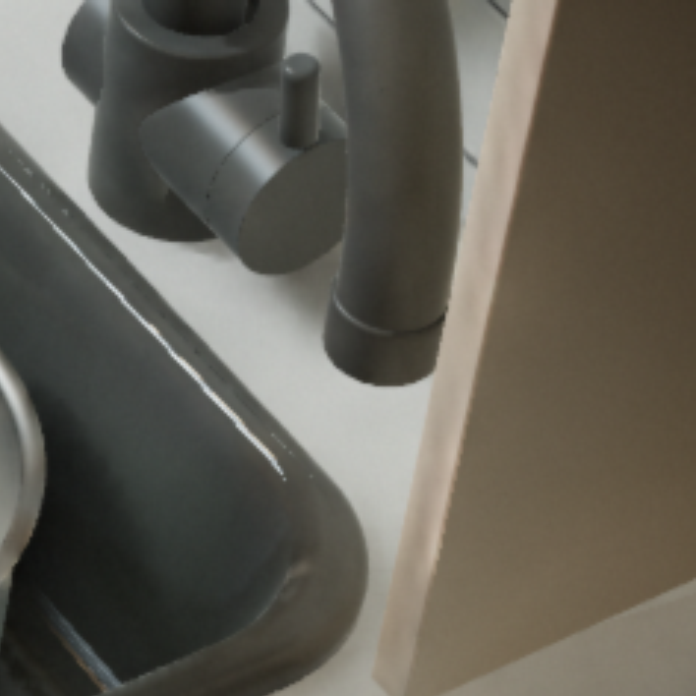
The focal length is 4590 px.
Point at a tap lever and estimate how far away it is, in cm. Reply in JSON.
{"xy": [308, 178], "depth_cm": 86.8}
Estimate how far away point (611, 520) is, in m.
0.813
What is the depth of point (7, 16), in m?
0.952
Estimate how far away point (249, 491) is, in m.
0.861
